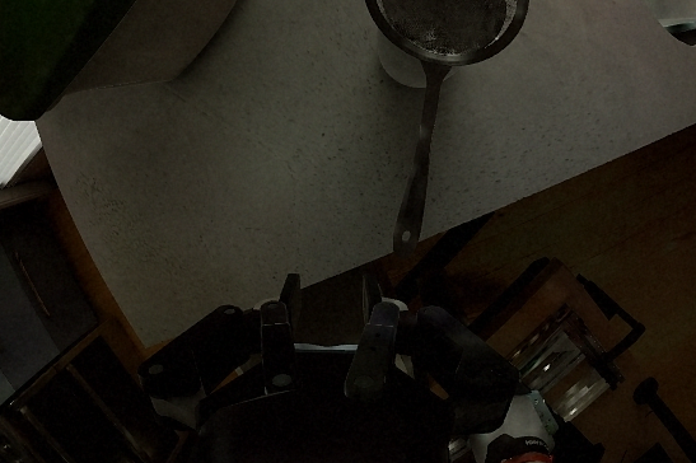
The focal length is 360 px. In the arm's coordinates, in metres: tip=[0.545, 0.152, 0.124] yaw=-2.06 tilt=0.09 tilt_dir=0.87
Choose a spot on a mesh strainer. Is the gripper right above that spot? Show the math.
Mesh strainer: at (417, 186)
Going straight down, the gripper lands at: (352, 214)
Error right in the image: about 0.050 m
Error up in the image: about 0.056 m
Image right, in the arm's axes = (cos(yaw), sin(yaw)) = (cos(-2.06), sin(-2.06)) = (-0.470, -0.883)
Image up, in the arm's axes = (-sin(yaw), cos(yaw)) = (0.883, -0.470)
Move = error right * image right + error up * image up = 0.050 * (-0.470, -0.883) + 0.056 * (0.883, -0.470) = (0.026, -0.070) m
Target = tip + move = (0.545, 0.152) + (0.026, -0.070) = (0.571, 0.082) m
Distance to move = sqrt(0.026^2 + (-0.070)^2) = 0.075 m
Lined up (within 0.02 m)? 0.075 >= 0.02, so no
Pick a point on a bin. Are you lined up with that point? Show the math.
Bin: at (115, 23)
Going straight down, the gripper lands at: (352, 214)
Error right in the image: about -0.139 m
Error up in the image: about 0.170 m
Image right, in the arm's axes = (cos(yaw), sin(yaw)) = (cos(-2.06), sin(-2.06)) = (-0.470, -0.883)
Image up, in the arm's axes = (-sin(yaw), cos(yaw)) = (0.883, -0.470)
Move = error right * image right + error up * image up = -0.139 * (-0.470, -0.883) + 0.170 * (0.883, -0.470) = (0.215, 0.043) m
Target = tip + move = (0.545, 0.152) + (0.215, 0.043) = (0.760, 0.195) m
Distance to move = sqrt(0.215^2 + 0.043^2) = 0.219 m
Lined up (within 0.02 m)? 0.219 >= 0.02, so no
